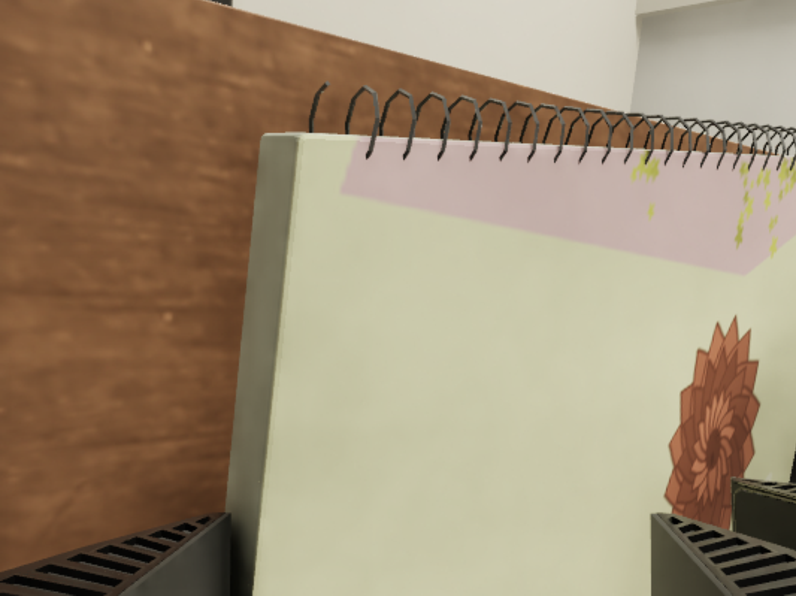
From the tips of the fingers, how far forward along the approach axis is the spot at x=242, y=64? A rough figure will do.
Answer: 1 centimetre
For the next grasp on the spot at x=242, y=64, shift left or shift right?
Options: right | left
Answer: left
how much distance between gripper fingers and the spot at x=692, y=462
Options: 6 centimetres | 4 centimetres | 10 centimetres | 15 centimetres
Answer: 10 centimetres
The spot at x=510, y=378 is the target. How far do I shift sideways and vertically to align?
Options: 1 centimetre to the right / 4 centimetres down | 1 centimetre to the right / 4 centimetres up
Answer: 1 centimetre to the right / 4 centimetres up
Going by the picture from the wrist, should the gripper shift up or shift down to point at the spot at x=242, y=64?
Options: down | up
Answer: up
